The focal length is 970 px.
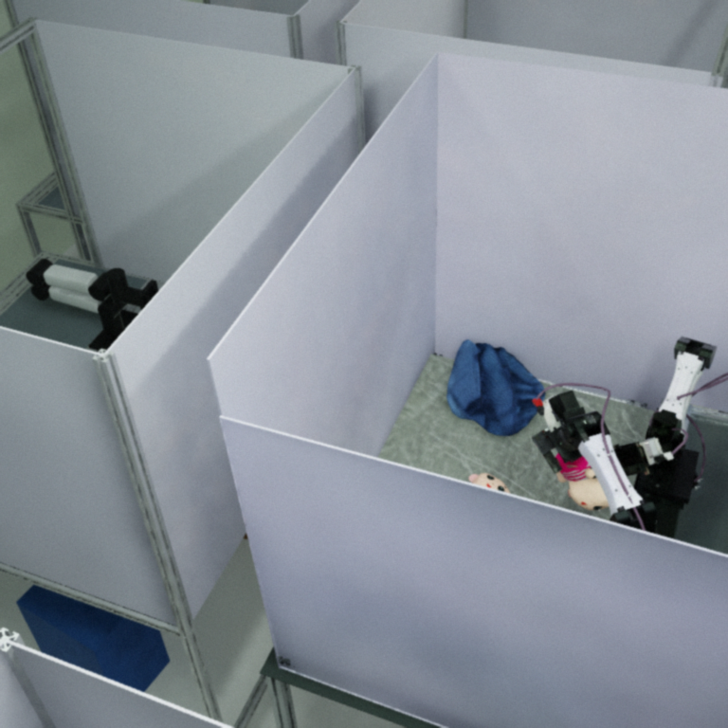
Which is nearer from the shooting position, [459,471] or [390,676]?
[390,676]

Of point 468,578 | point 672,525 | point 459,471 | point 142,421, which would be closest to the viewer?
point 468,578

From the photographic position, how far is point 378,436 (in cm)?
274.6

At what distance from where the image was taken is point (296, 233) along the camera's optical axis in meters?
2.459

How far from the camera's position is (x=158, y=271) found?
3.414 m

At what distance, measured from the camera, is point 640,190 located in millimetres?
2496

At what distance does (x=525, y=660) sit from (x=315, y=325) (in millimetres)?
807

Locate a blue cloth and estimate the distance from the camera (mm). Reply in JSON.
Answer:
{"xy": [503, 390], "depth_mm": 2908}

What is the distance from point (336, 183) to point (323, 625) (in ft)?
3.862

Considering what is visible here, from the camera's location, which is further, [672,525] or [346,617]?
[672,525]

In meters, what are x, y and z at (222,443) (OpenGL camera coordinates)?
(-0.343, -0.191, -2.338)

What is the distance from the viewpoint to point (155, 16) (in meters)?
3.016

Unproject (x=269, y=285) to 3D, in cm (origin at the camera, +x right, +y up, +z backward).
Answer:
(-17.6, 14.6, -179.9)

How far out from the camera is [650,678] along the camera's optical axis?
1.781m

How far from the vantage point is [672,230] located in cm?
253.9

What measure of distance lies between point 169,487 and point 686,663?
3.664 ft

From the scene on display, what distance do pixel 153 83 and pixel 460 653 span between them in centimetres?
186.7

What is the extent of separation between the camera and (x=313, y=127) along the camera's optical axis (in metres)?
2.404
